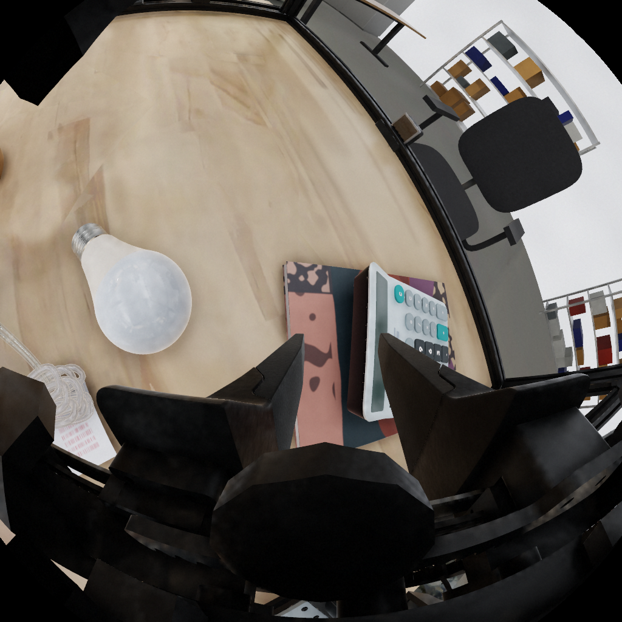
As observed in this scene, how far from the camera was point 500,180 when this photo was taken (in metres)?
0.89

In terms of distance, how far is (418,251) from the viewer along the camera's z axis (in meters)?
0.30

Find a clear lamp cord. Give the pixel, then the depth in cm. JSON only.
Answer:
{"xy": [12, 342], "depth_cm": 7.1}

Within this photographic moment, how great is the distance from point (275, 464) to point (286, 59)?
50.2 cm

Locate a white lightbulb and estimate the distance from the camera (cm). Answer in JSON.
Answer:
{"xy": [141, 314], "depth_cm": 10.7}

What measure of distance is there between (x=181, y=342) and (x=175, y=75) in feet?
1.02

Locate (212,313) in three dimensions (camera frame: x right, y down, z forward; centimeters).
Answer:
(-7.0, 0.2, 17.9)

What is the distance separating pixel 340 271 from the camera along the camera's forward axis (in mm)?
227

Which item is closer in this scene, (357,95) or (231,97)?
(231,97)

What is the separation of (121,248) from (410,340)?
0.22 m

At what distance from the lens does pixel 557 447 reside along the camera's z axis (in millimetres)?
28

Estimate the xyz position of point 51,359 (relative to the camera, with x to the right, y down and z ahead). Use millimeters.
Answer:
(-175, 33, 116)

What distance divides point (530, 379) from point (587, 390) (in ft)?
1.25

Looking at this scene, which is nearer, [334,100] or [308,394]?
[308,394]

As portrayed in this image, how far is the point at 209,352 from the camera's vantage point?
173mm

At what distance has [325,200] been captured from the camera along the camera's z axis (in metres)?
0.25

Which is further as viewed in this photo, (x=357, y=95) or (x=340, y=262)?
(x=357, y=95)

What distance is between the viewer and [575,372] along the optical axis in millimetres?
228

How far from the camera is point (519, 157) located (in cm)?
78.2
